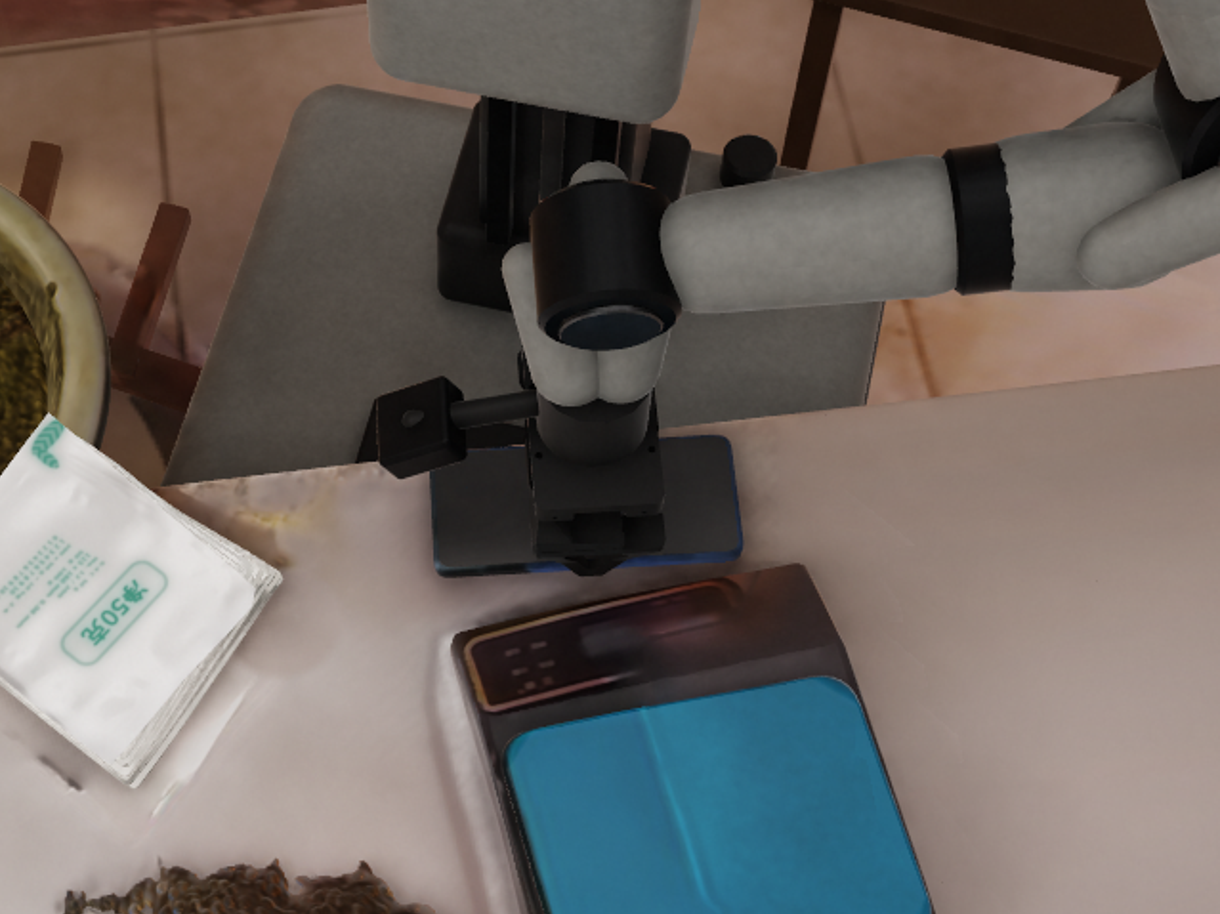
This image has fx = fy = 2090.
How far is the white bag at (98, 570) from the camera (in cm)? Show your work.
Real span ≈ 12.4 cm
Endpoints: (5, 681), (155, 504)
Span in pixels = √((155 - 5)² + (681 - 504)²) = 232 px
Distance = focal length × real span / span in pixels = 2090 × 12.4 / 232 = 111.7 cm
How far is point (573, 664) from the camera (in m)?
1.07
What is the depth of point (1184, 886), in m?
1.04
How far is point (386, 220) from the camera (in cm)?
155.5
